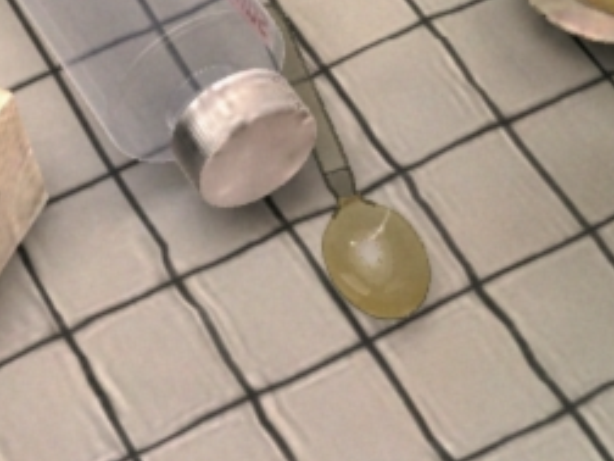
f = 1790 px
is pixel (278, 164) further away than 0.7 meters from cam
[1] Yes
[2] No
2
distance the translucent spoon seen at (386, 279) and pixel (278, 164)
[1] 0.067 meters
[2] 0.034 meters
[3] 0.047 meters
3
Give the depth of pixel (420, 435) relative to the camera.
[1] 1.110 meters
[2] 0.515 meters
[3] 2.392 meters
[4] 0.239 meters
2
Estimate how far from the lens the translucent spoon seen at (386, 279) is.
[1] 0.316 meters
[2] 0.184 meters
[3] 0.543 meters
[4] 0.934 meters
3
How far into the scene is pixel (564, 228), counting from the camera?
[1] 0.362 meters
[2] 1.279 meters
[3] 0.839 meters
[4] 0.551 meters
4
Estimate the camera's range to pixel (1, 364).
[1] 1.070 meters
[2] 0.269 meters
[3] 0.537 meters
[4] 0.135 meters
3
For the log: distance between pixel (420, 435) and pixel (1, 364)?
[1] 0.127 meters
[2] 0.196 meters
1
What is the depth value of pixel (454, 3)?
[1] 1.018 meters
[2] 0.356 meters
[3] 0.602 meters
3
